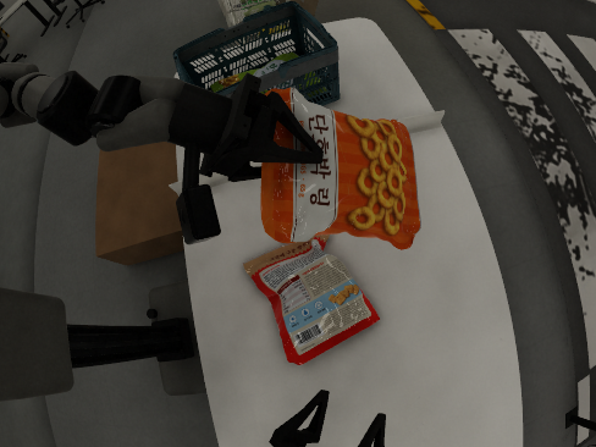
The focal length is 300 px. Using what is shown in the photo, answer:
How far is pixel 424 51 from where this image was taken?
1571 mm

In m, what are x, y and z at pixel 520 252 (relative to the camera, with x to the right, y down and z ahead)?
(1.078, 0.121, 1.166)

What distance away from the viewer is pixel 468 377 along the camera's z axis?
434 mm

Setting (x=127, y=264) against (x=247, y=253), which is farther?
(x=127, y=264)

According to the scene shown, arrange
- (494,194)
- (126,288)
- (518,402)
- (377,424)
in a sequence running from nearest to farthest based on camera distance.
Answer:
1. (377,424)
2. (518,402)
3. (494,194)
4. (126,288)

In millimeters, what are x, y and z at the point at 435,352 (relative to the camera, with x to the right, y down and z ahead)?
(248, 222, 459)

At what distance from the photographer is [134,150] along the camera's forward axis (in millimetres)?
1288

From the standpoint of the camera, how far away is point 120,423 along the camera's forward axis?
3.689 ft

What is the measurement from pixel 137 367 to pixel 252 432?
1.10 metres

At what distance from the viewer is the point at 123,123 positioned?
21.4cm

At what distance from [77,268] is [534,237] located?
8.221 ft

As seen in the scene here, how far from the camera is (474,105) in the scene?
4.658 feet

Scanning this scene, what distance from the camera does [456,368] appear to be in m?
0.44

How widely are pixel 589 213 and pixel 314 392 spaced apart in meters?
1.83

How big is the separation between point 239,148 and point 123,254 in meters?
1.25

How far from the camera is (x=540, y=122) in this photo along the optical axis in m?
1.34

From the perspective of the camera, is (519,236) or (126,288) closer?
(519,236)

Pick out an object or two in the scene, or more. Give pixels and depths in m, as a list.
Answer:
- orange snack bag (371, 178): 0.320 m
- dark teal basket (258, 21): 0.557 m
- table divider (423, 120): 0.566 m
